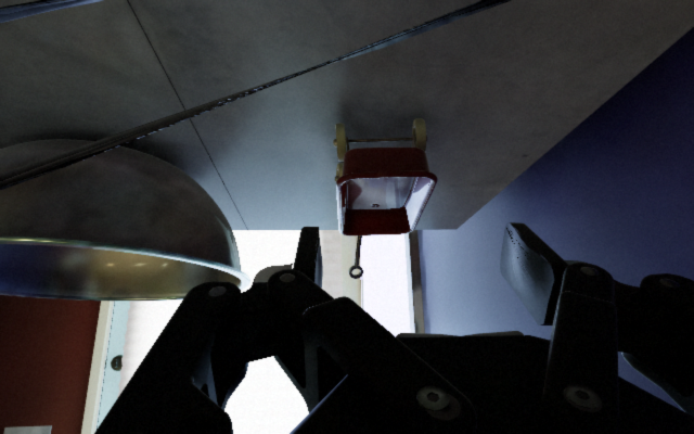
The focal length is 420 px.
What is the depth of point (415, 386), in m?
0.07
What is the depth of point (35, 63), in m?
0.18
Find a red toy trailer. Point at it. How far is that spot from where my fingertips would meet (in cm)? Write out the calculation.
Where the fingertips would meet: pixel (408, 241), depth ≈ 17.1 cm
Red toy trailer: pixel (382, 199), depth ≈ 27.8 cm
Ahead = object depth - fingertip depth = 27.8 - 17.1 = 10.7 cm
Right of the fingertips ≈ -0.2 cm
Down from the fingertips ≈ -2.2 cm
Distance = √(ahead² + right² + down²) = √(10.7² + (-0.2)² + (-2.2)²) = 10.9 cm
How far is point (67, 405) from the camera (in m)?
1.61
